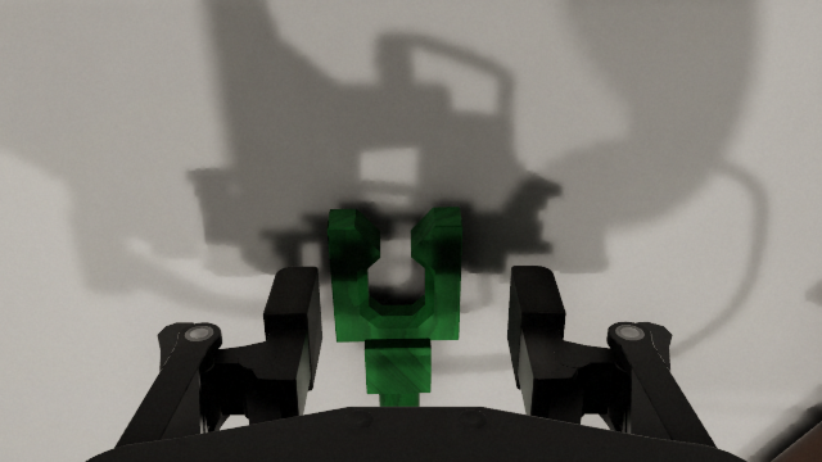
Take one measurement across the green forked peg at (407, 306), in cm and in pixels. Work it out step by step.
Physical size ≈ 2.8 cm
Edges: (333, 306), (459, 306)
Size in pixels = 459 - 333 = 126 px
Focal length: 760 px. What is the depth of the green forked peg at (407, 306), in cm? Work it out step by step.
Depth = focal length × physical size / size in pixels = 760 × 2.8 / 126 = 16.9 cm
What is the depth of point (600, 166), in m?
0.163
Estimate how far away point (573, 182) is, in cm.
16.5
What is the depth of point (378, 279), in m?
0.178
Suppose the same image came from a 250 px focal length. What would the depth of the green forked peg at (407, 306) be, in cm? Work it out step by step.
Depth = focal length × physical size / size in pixels = 250 × 2.8 / 126 = 5.6 cm
